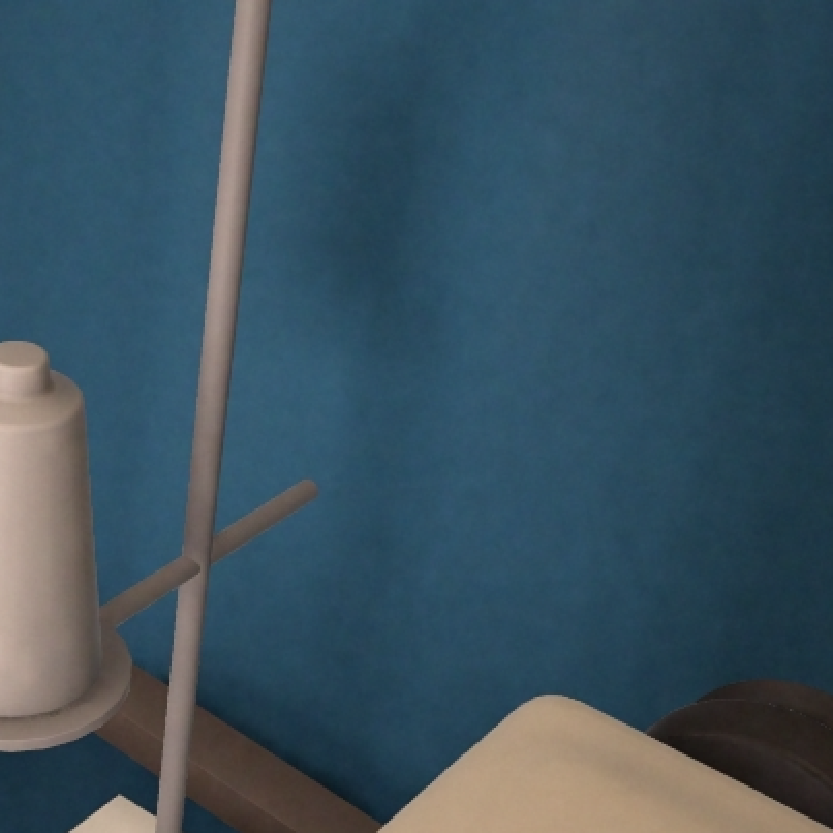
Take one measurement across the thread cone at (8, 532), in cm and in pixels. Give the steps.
Actual span ≈ 13.1 cm
Edge pixels: (8, 341), (8, 717)
Apparent span = 717 - 341 = 376 px
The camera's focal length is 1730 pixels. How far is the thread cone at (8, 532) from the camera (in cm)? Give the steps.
Distance = focal length · actual span / apparent span = 1730 · 13.1 / 376 = 60.3 cm
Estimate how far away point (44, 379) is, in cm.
55.7
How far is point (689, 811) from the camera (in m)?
0.372
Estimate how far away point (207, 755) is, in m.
1.056
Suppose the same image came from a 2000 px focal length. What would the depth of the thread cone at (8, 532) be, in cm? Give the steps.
Distance = focal length · actual span / apparent span = 2000 · 13.1 / 376 = 69.7 cm
